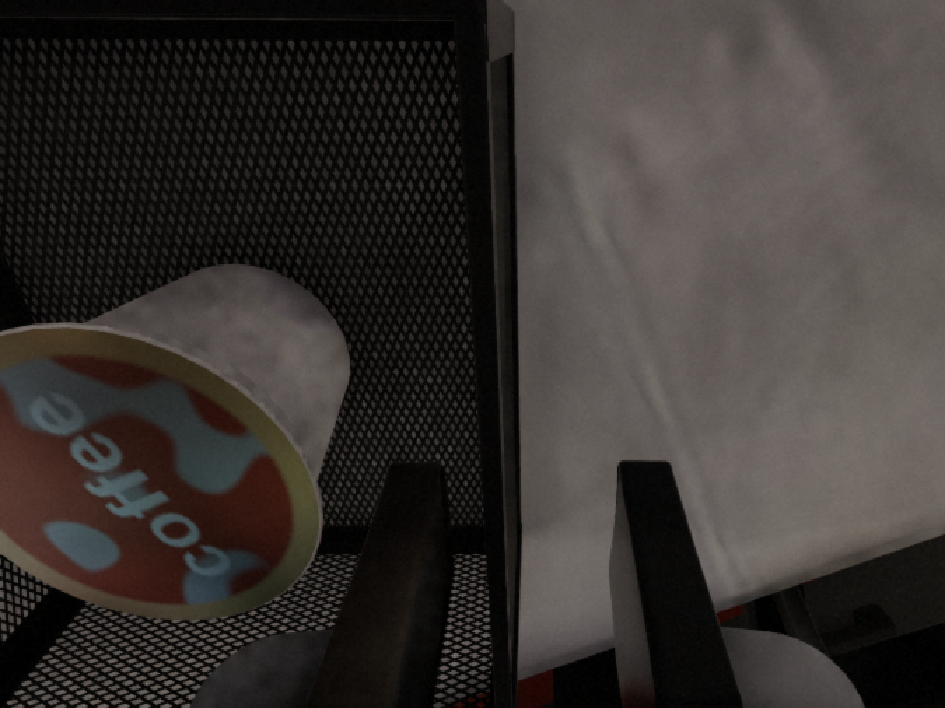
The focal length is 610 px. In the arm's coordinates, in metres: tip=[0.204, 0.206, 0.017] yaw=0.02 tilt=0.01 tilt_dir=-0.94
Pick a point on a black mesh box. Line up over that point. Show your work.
Black mesh box: at (39, 631)
Where the gripper would land: (531, 368)
Offset right in the picture: about -0.100 m
Offset up in the picture: about -0.045 m
Picture right, in the arm's axes = (cos(yaw), sin(yaw)) = (cos(0.02), sin(0.02)) = (1.000, 0.020)
Picture up, in the arm's axes = (-sin(yaw), cos(yaw)) = (-0.020, 1.000)
Move = offset right * picture right + offset up * picture up = -0.100 * (1.000, 0.020) + (-0.045) * (-0.020, 1.000) = (-0.099, -0.047) m
New position = tip + move = (0.204, 0.206) + (-0.099, -0.047) = (0.105, 0.159) m
Length of the move = sqrt((-0.099)^2 + (-0.047)^2) = 0.110 m
Lined up before moving (within 0.02 m)? 0.110 >= 0.02, so no
